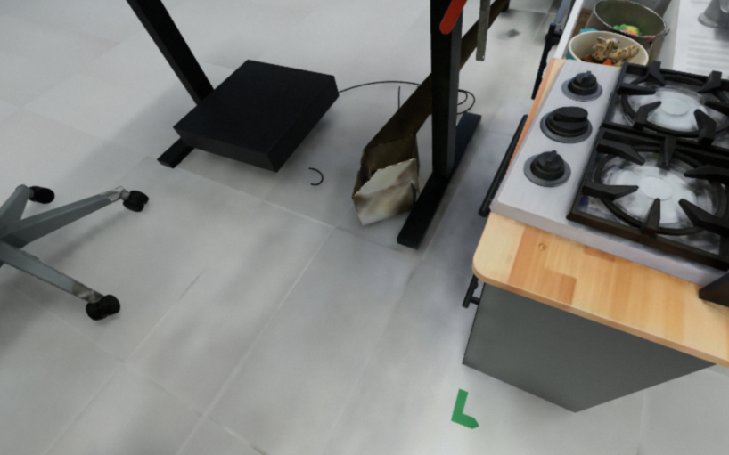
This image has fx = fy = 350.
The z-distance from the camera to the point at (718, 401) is 67.3 centimeters.
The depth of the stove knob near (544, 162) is 36.2 centimeters.
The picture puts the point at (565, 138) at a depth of 39.2 centimeters.
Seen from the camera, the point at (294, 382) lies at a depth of 87.2 centimeters.
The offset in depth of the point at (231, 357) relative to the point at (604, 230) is 62.3 centimeters.
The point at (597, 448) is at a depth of 67.3 centimeters.
